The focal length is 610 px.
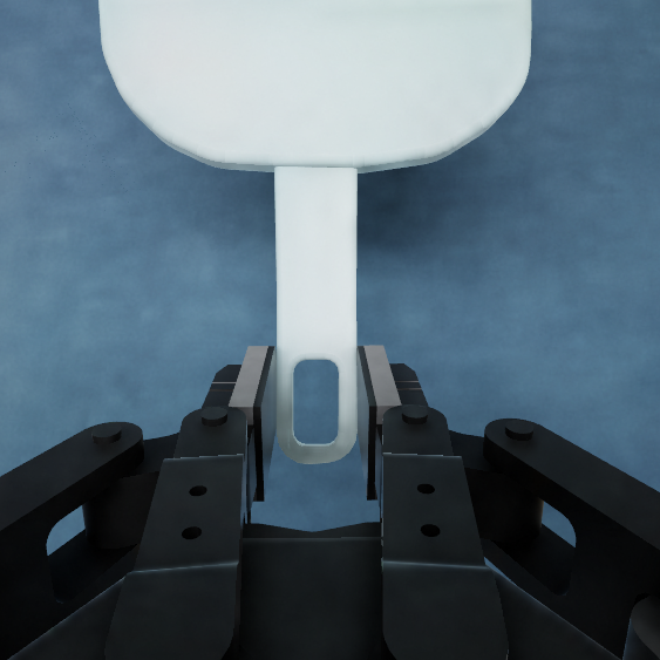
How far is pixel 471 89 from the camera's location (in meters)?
0.161

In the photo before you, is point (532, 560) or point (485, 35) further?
point (485, 35)

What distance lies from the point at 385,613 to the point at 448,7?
0.510 feet

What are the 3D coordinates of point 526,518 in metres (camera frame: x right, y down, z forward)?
(0.035, 0.034, 0.111)

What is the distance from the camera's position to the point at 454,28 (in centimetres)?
16.2

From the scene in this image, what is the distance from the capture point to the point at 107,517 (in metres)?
0.109

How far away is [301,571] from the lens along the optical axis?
0.080 metres

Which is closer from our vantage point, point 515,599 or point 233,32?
point 515,599

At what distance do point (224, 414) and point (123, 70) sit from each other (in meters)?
0.102

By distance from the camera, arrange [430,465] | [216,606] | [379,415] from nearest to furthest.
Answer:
[216,606] < [430,465] < [379,415]

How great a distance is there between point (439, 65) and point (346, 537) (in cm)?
12.8

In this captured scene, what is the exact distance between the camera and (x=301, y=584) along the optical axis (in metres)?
0.078

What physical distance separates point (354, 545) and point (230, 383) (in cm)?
6.6

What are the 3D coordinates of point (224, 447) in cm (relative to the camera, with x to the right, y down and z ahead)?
(-1.8, 2.0, 10.7)

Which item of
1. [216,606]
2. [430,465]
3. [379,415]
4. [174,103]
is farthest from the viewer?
[174,103]

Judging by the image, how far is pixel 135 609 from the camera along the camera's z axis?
6.3 centimetres

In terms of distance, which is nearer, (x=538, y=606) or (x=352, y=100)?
(x=538, y=606)

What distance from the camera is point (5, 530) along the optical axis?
0.285 ft

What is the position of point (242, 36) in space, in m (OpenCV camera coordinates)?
(-0.024, -0.078, 0.161)

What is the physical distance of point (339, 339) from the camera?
0.159 metres

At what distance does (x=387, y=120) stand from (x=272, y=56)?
35mm

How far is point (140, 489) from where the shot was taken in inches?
4.29

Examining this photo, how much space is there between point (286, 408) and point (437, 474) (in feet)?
0.237
